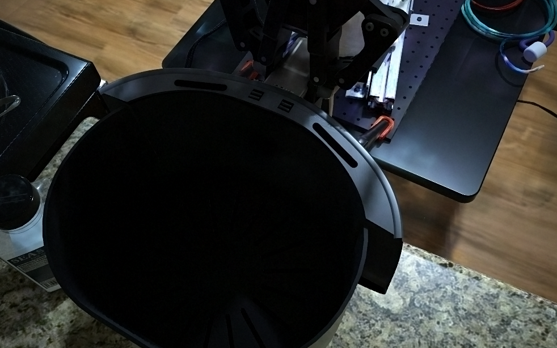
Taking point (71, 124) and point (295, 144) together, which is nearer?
point (295, 144)

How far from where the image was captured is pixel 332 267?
44.3cm

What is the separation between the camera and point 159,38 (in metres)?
2.115

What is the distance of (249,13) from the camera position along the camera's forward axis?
1.288ft

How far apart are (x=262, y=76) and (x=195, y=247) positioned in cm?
53.5

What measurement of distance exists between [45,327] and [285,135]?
429mm

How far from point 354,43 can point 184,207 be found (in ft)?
1.585

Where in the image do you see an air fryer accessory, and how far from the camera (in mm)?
[205, 281], 443 mm

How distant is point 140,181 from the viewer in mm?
462

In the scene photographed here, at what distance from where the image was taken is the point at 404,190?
1728mm

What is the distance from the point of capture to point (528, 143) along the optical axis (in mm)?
1793

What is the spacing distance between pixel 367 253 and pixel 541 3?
85.0cm

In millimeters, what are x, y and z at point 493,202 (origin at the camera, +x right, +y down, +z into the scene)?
(686, 90, 1692)

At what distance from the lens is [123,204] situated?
46.0 centimetres

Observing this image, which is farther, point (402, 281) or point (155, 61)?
point (155, 61)

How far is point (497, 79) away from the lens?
3.018 ft

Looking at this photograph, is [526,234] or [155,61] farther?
[155,61]

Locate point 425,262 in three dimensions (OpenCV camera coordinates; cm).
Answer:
(18.0, 10.8, 64.7)
